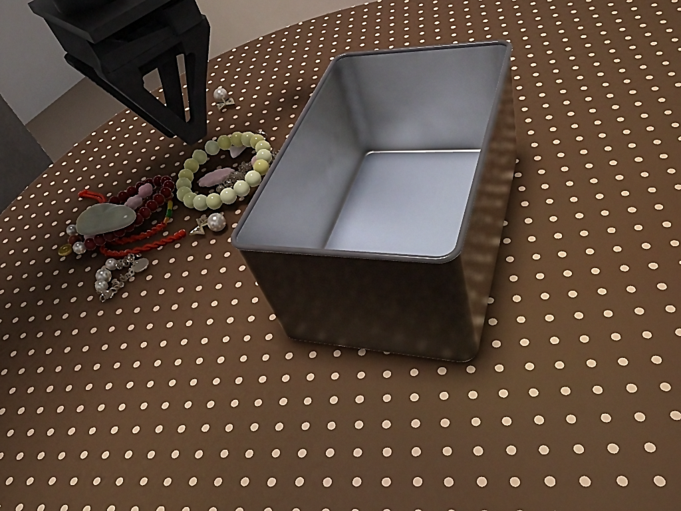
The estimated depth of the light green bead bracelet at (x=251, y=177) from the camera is 36.5 centimeters.
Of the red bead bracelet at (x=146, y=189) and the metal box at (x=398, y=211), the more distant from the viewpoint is the red bead bracelet.
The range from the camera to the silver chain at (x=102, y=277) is 35.0 centimeters.
